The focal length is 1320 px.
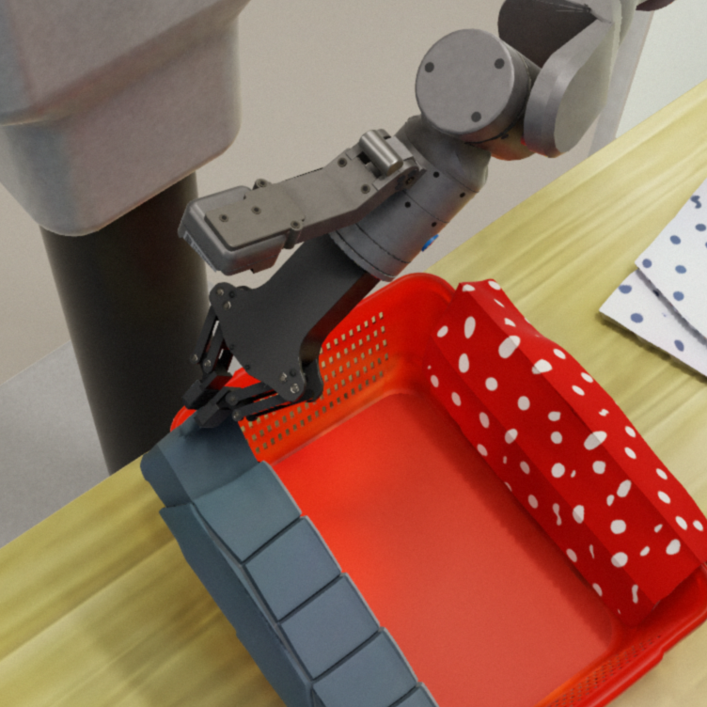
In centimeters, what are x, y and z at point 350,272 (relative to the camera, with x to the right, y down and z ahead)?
(-0.2, -4.7, 75.9)

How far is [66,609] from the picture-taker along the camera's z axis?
1014 mm

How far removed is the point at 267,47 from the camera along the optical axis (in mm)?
2320

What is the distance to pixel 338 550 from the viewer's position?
41.07 inches

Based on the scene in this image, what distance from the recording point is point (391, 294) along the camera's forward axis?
1.048 metres

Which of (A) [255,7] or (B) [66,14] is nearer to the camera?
(B) [66,14]

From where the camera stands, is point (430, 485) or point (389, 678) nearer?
point (389, 678)

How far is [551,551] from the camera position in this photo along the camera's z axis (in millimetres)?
1049

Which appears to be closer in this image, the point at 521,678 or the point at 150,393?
the point at 521,678

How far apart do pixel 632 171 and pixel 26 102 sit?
673mm

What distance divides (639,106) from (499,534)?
688 mm

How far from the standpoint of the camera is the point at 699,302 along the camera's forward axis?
3.774 feet

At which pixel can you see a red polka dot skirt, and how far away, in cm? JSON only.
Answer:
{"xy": [547, 458], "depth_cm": 98.6}

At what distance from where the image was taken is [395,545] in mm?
1047

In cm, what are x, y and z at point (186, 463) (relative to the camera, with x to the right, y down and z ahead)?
(-10.5, 6.9, 82.8)

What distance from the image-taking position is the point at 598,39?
2.303ft

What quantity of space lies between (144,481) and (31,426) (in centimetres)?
60.2

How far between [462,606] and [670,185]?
0.468 metres

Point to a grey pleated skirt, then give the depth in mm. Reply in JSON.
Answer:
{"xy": [210, 483], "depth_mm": 837}
